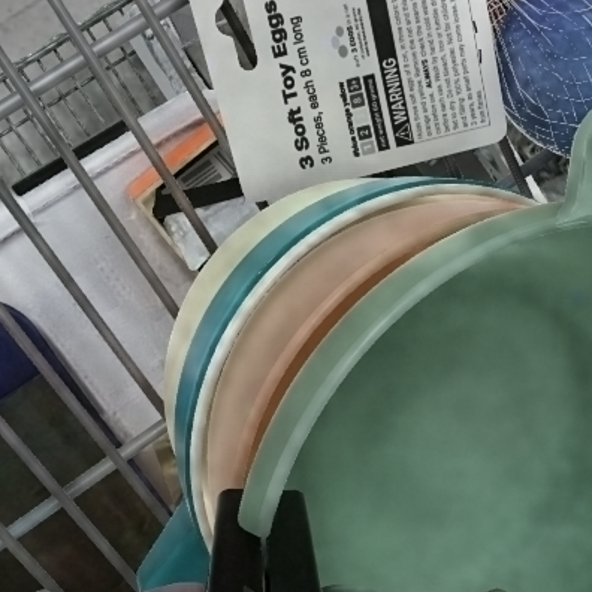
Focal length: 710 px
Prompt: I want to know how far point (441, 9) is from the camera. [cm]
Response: approx. 18.7 centimeters

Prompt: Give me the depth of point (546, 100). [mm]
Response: approx. 184 millimeters

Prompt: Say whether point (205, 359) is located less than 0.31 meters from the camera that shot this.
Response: yes

